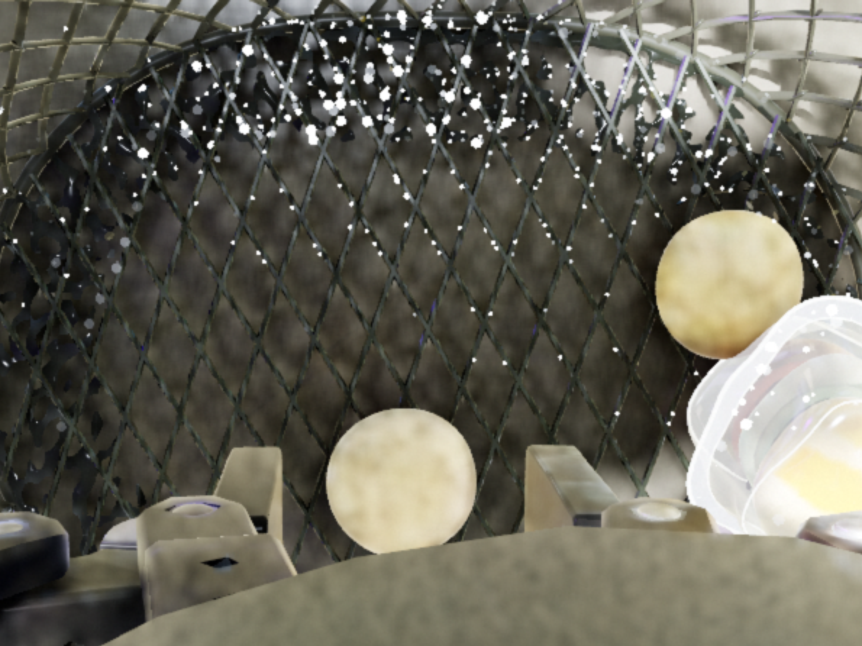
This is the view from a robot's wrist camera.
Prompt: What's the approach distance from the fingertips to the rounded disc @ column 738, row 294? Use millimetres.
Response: 14 millimetres or so.

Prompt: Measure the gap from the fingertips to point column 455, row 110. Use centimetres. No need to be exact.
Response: Approximately 7 centimetres.

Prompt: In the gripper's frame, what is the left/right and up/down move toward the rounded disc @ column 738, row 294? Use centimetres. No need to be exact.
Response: The gripper should go 5 centimetres to the right and 3 centimetres up.

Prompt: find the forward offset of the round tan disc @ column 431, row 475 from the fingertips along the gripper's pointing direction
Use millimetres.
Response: Approximately 13 millimetres.

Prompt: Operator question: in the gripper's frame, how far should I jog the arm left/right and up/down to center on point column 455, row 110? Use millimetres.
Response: Aligning the claw with point column 455, row 110 in the gripper frame takes 10 millimetres to the right and 59 millimetres up.

